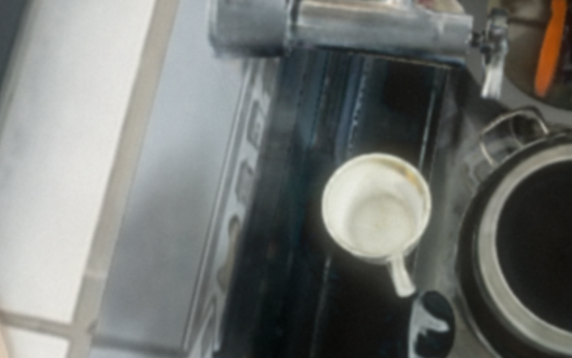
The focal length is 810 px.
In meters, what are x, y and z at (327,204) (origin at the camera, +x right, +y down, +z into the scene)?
(0.029, 0.017, 0.553)

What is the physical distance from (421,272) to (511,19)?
0.268m

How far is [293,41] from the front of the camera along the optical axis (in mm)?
420

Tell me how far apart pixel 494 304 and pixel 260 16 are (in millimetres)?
334

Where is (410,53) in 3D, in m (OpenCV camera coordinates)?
(0.063, -0.063, 0.407)

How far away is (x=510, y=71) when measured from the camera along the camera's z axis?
780 millimetres

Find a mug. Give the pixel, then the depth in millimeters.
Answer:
(374, 224), 616 millimeters

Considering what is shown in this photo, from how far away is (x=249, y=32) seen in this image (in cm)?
41.3

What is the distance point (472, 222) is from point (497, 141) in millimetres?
130

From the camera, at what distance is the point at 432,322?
0.584 m

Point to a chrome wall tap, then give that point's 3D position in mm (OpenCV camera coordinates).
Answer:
(272, 28), at (-6, -76, 411)

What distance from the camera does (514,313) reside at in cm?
62.0

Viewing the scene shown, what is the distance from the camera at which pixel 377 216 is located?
61.7 centimetres

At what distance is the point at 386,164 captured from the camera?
564 mm

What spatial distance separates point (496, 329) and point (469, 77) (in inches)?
10.51

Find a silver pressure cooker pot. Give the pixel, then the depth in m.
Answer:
[546,238], 0.643 m

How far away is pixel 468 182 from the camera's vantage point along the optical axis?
77.6 centimetres

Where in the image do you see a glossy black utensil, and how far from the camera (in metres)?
[425, 315], 0.587 metres
